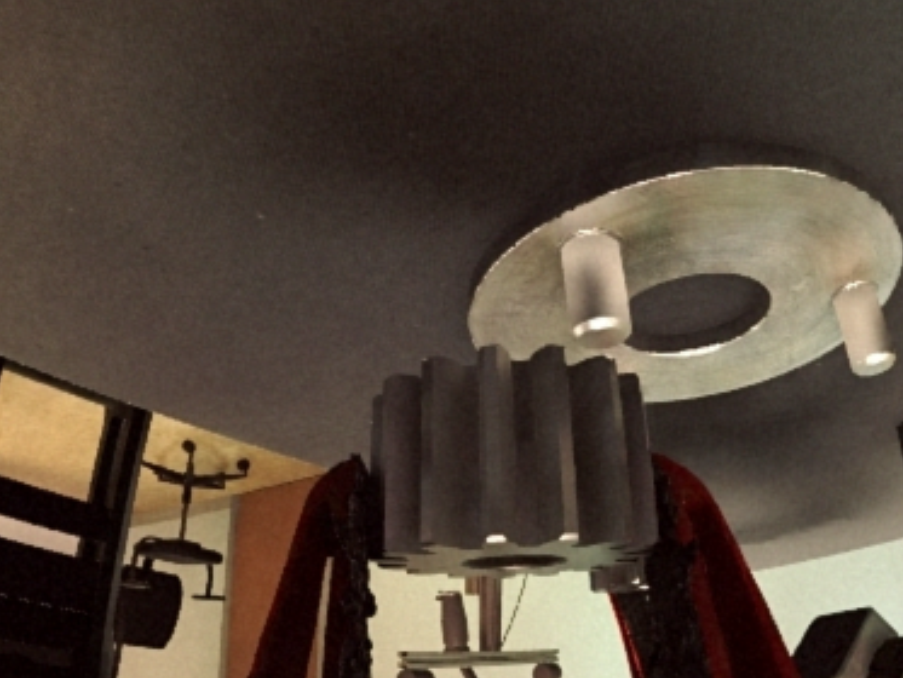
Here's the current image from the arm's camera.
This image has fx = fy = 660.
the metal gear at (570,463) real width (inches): 1.6
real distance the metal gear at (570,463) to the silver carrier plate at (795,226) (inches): 4.4
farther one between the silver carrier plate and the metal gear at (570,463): silver carrier plate
